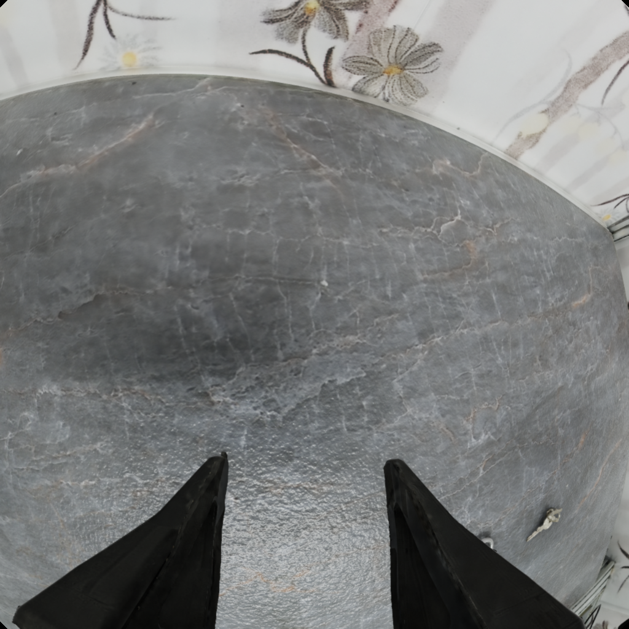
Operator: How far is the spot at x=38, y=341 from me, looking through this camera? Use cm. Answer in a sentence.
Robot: The depth of the spot at x=38, y=341 is 13.9 cm.
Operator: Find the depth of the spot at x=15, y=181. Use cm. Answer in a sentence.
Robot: Measured from the camera, the spot at x=15, y=181 is 14.7 cm away.
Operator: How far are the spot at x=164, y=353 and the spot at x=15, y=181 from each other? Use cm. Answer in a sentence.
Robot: Taking depth into account, the spot at x=164, y=353 and the spot at x=15, y=181 are 21.2 cm apart.
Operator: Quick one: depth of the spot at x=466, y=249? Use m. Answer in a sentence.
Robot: Looking through the camera, the spot at x=466, y=249 is about 0.236 m away.
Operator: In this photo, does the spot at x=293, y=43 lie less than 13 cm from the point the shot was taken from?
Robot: no
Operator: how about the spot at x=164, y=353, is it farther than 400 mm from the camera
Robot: no
